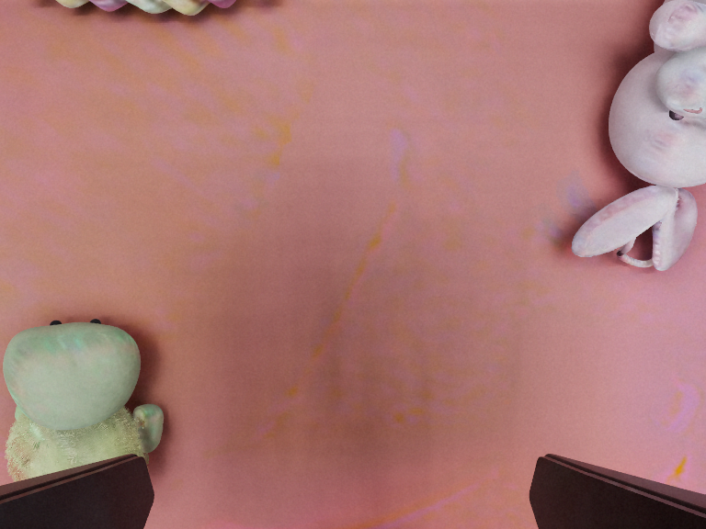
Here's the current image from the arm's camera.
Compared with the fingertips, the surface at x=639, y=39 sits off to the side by 3.5 inches right.
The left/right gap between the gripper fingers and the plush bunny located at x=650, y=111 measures 3.2 inches right.
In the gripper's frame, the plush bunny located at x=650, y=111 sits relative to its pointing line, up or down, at 1.8 inches up.
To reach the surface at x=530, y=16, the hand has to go right.
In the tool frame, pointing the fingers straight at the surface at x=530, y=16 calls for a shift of 2.2 inches right and 2.6 inches up.
